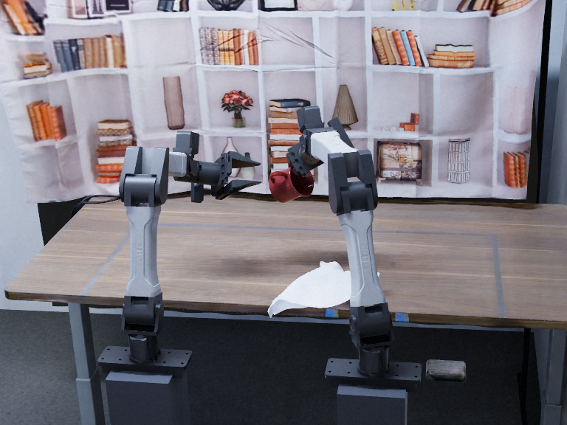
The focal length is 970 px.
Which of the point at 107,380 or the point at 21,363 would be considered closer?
the point at 107,380

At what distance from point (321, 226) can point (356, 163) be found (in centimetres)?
76.9

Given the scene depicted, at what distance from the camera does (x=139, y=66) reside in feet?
9.45

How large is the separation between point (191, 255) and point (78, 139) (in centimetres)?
64.2

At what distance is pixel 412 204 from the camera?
9.630 ft

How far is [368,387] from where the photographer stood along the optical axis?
201.1 cm

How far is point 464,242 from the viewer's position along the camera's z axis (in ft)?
8.74

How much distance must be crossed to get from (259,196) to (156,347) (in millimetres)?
1018

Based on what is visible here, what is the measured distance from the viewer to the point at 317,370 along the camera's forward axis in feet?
12.16

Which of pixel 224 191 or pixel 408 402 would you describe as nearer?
pixel 224 191

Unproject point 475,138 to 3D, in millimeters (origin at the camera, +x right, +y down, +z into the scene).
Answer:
(567, -219, 2843)

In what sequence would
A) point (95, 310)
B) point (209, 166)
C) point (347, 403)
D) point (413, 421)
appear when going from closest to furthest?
point (347, 403)
point (209, 166)
point (413, 421)
point (95, 310)

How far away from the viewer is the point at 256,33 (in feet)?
9.20

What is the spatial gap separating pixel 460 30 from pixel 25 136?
137.4cm

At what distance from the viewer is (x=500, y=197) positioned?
2.86 metres

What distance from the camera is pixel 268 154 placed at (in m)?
2.93

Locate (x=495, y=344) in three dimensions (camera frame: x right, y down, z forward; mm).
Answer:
(841, 527, 3835)
